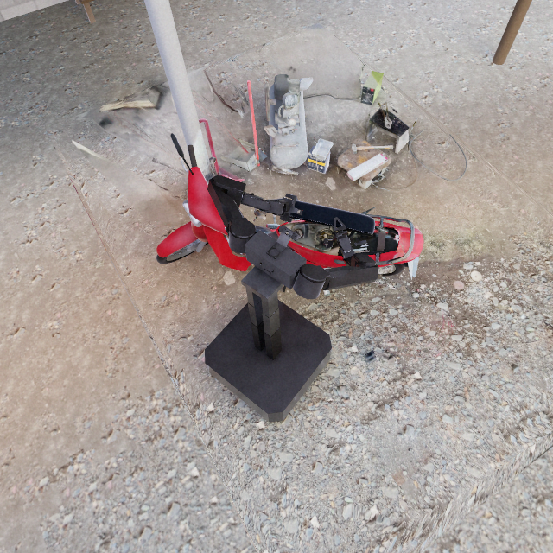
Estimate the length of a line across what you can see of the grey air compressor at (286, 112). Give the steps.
True size ≈ 77.3 cm
Edges: (282, 168), (289, 76)
Size in pixels = √((289 - 282)² + (168 - 76)²) = 92 px
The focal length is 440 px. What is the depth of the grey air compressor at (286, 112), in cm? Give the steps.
Depth = focal length × true size / size in pixels = 440 × 77.3 / 92 = 369.7 cm
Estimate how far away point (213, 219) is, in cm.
233.5
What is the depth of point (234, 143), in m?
3.916
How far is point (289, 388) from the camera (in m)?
2.523
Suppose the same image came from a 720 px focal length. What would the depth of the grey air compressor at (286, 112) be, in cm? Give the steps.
Depth = focal length × true size / size in pixels = 720 × 77.3 / 92 = 605.0 cm
